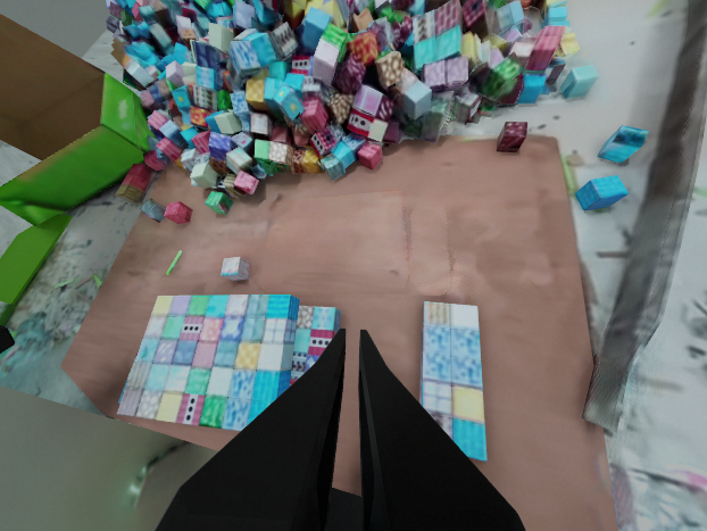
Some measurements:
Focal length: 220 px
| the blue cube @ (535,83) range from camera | 24.1 centimeters |
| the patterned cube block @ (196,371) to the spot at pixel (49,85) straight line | 40.6 centimeters |
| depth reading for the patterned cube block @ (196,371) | 17.7 centimeters |
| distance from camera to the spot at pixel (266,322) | 18.0 centimeters |
